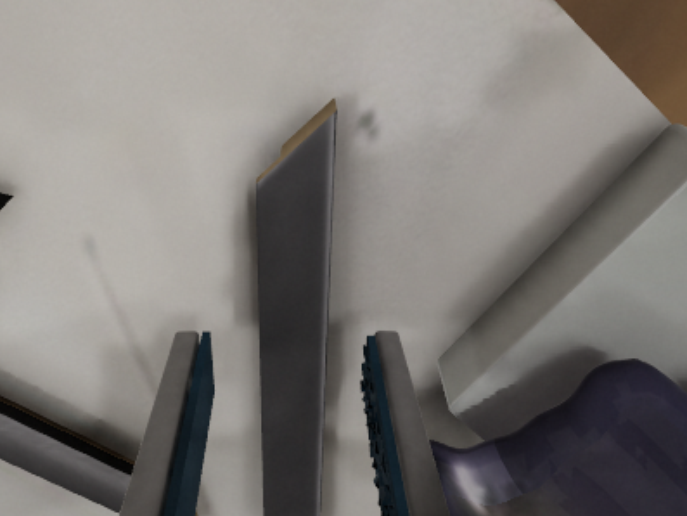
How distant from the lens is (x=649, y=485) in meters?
0.150

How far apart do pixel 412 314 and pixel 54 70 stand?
4.70 inches

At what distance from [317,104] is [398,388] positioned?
2.73 inches

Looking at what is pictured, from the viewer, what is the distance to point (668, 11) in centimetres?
55.3

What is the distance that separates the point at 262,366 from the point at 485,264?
0.070 meters

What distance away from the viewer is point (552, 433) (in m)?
0.147

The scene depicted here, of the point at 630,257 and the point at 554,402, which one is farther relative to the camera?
the point at 554,402

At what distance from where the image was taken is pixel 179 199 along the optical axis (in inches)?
6.03

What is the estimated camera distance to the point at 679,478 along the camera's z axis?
14.9cm

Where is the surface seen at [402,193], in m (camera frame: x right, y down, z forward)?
(0.015, -0.018, 0.157)

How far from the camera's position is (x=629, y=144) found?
15.4 cm

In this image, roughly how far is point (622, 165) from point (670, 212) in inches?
0.78

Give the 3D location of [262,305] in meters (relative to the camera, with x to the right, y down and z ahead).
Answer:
(-0.023, 0.012, 0.161)

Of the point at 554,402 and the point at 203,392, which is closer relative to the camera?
the point at 203,392

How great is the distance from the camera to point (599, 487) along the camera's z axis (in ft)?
0.497

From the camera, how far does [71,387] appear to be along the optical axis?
18.7 cm

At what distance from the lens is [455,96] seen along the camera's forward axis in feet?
0.469

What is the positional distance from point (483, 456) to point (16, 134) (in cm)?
14.3

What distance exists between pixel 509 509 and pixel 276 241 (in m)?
0.084

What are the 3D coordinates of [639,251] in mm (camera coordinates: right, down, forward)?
(71, -3, 149)
